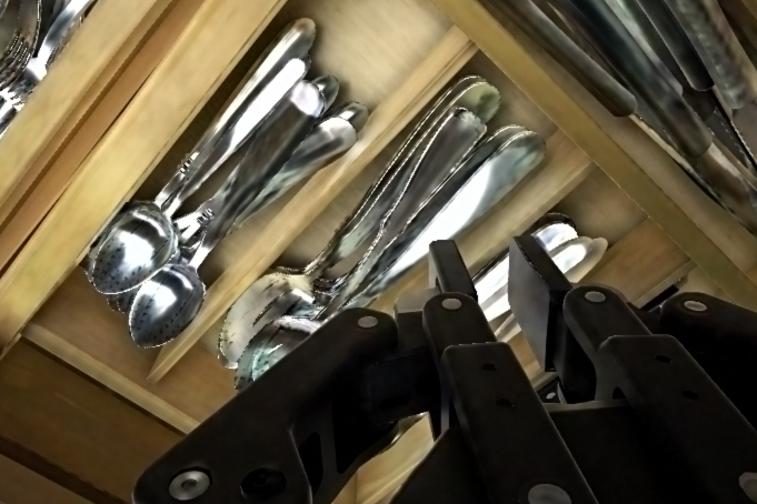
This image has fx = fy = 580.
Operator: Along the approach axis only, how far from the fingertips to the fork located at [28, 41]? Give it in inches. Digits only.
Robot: 3.9
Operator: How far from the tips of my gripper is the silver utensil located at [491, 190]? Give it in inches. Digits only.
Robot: 3.7
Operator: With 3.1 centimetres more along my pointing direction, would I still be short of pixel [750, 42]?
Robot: Yes
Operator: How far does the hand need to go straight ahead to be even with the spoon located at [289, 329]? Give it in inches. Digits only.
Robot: 4.1
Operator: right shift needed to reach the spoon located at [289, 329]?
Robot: No
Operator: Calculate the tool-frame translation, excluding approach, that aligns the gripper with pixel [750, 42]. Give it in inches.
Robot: 4.3 right, 2.4 up
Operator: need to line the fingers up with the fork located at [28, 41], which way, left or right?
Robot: left
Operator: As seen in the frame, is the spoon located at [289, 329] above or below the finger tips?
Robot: Below
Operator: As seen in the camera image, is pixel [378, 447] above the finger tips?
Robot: No
